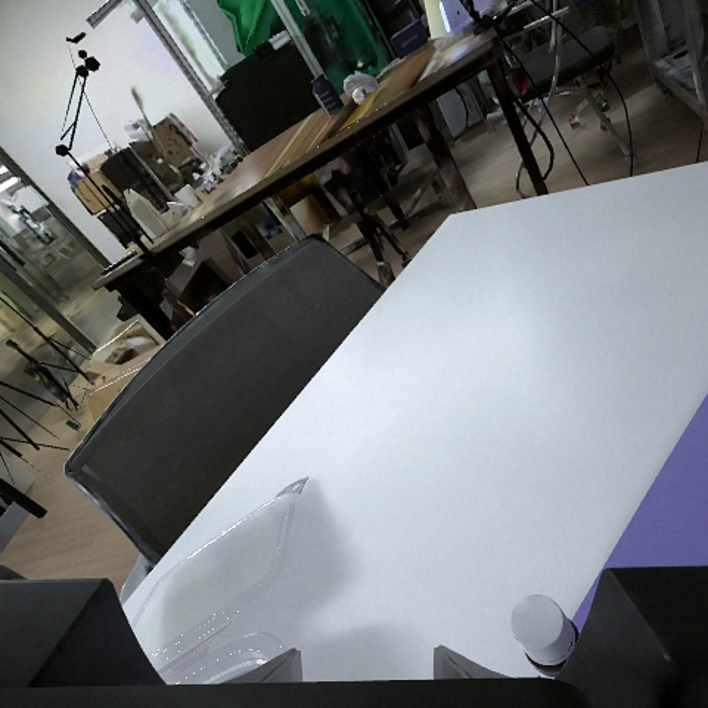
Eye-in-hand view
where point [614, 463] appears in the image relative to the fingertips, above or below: above
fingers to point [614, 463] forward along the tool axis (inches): 7.0
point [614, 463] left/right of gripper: right
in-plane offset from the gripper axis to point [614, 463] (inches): right by 6.2 and down by 1.9
